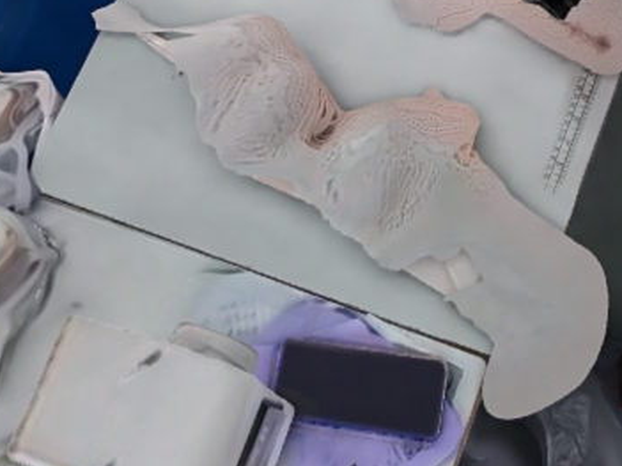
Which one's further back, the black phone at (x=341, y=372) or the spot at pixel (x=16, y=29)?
the spot at pixel (x=16, y=29)

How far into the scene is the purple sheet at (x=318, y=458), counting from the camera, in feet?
3.7 feet

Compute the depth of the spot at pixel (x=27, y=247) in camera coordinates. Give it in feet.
4.1 feet

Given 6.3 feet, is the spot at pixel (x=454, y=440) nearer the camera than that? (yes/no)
yes

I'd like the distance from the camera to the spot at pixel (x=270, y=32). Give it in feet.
4.0 feet

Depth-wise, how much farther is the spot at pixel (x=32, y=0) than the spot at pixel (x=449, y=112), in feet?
0.9 feet

